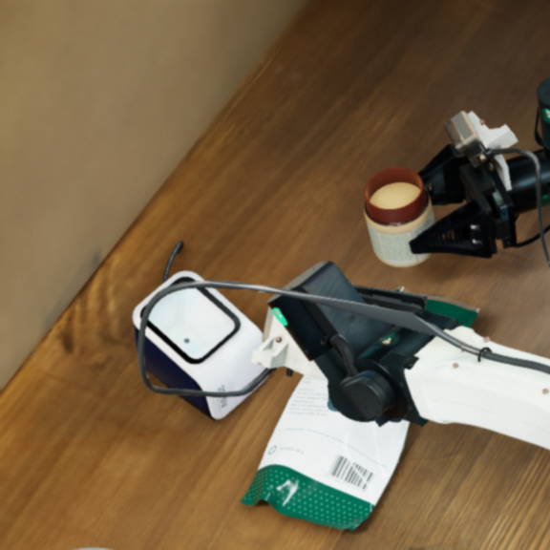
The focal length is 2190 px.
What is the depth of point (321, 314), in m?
1.71
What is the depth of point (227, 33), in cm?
241.6
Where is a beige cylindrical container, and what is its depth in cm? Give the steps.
Position in the image: (409, 200)
Endpoints: (388, 169), (412, 266)
Span in pixels = sqrt((412 - 388)^2 + (266 - 169)^2) = 100 px
Real span: about 10.0 cm
Depth = focal length * real span / span in pixels = 2190 * 10.0 / 100 = 219.0 cm
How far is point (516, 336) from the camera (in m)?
2.22
